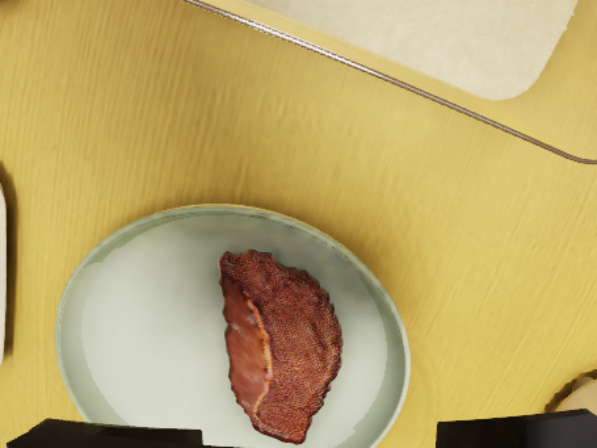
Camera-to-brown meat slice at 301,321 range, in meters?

0.285 m

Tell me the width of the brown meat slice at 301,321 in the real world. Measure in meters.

0.067 m

